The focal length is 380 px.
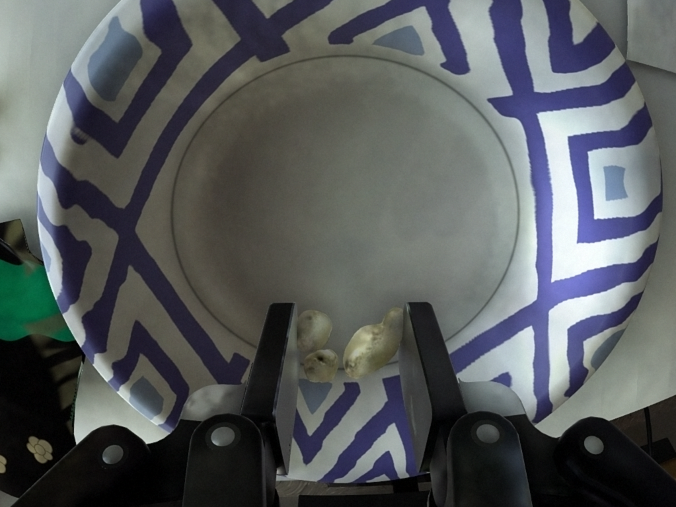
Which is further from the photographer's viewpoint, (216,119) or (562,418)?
(562,418)

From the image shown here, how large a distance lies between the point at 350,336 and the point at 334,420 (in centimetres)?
2.9

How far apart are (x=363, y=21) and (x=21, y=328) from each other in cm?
13.1

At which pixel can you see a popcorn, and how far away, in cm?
[380, 343], 9.1 cm

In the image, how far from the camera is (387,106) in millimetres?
89

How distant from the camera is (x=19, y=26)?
0.07 meters

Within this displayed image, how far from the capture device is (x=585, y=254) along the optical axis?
8.3cm

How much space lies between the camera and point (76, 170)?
61mm

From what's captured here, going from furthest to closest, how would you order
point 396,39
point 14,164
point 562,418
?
point 562,418
point 14,164
point 396,39

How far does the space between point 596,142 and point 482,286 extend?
0.06m

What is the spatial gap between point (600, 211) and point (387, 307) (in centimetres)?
6.9

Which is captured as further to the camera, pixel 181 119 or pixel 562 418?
pixel 562 418

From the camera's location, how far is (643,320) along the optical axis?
0.414 ft

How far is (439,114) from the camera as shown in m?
0.09

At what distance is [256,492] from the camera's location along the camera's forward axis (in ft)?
0.15

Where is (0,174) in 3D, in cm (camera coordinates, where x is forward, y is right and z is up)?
(9.4, -11.6, 2.9)

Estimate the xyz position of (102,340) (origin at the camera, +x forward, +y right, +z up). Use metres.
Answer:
(0.082, -0.059, -0.021)

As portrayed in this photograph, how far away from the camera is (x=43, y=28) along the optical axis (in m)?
0.07
